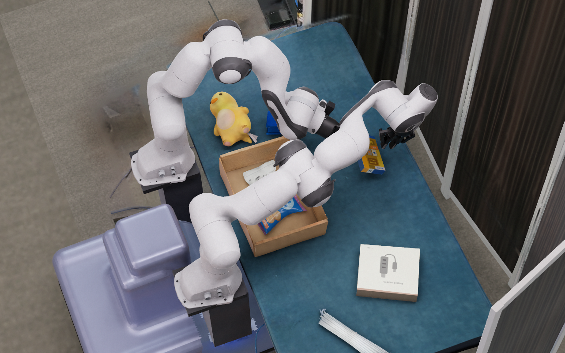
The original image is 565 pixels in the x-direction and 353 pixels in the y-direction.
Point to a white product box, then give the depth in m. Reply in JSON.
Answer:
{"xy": [378, 261], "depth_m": 3.803}

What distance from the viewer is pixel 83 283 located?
13.864 ft

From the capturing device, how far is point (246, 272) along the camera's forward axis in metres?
3.846

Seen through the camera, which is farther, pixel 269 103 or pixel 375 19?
pixel 375 19

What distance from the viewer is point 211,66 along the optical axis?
3612 mm

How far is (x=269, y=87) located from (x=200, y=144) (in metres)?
0.542

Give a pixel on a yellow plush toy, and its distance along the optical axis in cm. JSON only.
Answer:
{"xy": [236, 125], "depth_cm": 402.9}

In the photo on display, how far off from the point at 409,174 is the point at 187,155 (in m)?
0.777

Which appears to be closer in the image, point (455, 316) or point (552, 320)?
point (552, 320)

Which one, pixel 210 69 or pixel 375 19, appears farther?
pixel 375 19

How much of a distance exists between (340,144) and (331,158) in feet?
0.171

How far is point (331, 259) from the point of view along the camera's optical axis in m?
3.865

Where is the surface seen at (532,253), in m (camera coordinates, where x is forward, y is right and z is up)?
(4.226, 0.916, -0.281)

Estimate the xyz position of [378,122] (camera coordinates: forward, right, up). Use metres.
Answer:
(4.154, 0.348, 0.197)

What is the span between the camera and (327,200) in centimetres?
350.6

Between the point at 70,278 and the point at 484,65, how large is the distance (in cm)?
168.0

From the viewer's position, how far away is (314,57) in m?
4.311

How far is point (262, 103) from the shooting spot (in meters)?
4.203

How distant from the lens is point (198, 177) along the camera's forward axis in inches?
160.55
